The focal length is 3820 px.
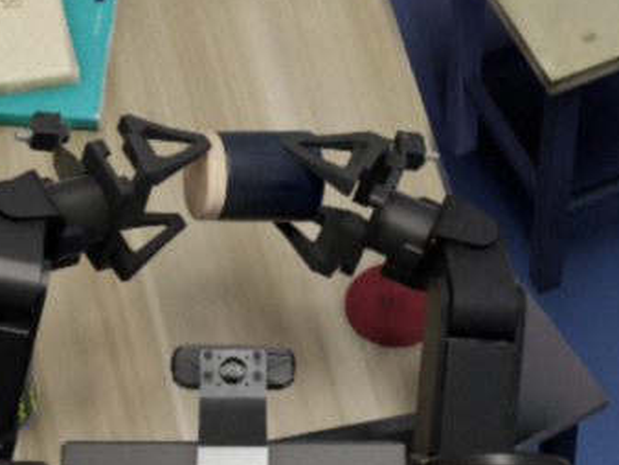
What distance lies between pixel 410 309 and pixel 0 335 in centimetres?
49.3

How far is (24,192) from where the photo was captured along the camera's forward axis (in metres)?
3.163

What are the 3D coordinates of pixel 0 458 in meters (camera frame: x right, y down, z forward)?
(-0.257, 0.188, 3.189)

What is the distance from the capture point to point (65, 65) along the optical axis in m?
3.610

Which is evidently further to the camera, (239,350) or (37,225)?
(37,225)

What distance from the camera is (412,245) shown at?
325.9 centimetres

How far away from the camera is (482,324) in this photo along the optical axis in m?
3.230

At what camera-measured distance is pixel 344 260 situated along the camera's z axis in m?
3.296

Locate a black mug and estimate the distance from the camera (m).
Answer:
[219, 192], 3.235 m

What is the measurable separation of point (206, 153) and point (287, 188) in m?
0.076

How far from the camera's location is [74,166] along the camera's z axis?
10.583ft

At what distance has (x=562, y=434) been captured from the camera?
3.847 meters

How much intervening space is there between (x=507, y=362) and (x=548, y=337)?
0.614 m

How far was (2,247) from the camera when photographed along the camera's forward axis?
10.263ft

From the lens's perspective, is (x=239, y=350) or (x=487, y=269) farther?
(x=487, y=269)

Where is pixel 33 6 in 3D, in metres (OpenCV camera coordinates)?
(-0.263, -0.216, 3.653)

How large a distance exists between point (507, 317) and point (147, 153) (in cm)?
33.7

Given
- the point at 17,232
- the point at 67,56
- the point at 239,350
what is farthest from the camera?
the point at 67,56
